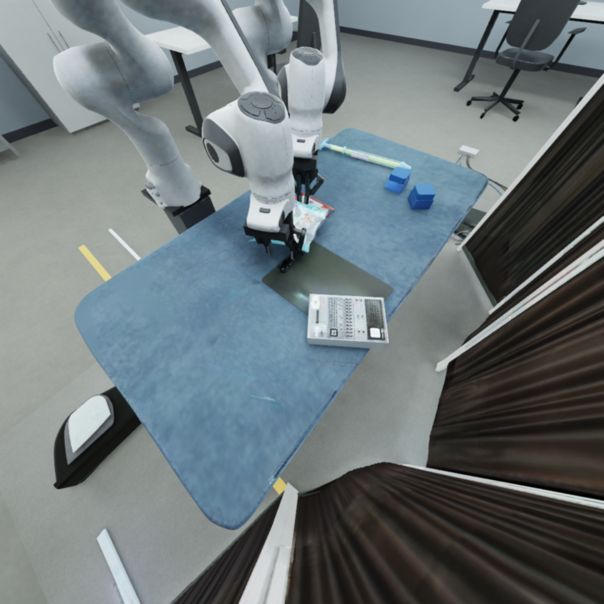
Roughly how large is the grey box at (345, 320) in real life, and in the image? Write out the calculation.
True size ~ 18.7 cm
Opposite edges: (307, 319), (386, 323)
Apparent size = sqrt((386 - 307)**2 + (323 - 319)**2) = 79 px
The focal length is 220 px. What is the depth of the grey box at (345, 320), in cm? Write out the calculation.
Distance from the camera = focal length * true size / apparent size = 220 * 18.7 / 79 = 52.1 cm
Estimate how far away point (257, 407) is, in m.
0.491
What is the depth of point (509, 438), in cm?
50.3
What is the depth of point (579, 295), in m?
0.474
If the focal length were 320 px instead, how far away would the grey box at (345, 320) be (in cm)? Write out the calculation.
Distance from the camera = focal length * true size / apparent size = 320 * 18.7 / 79 = 75.7 cm
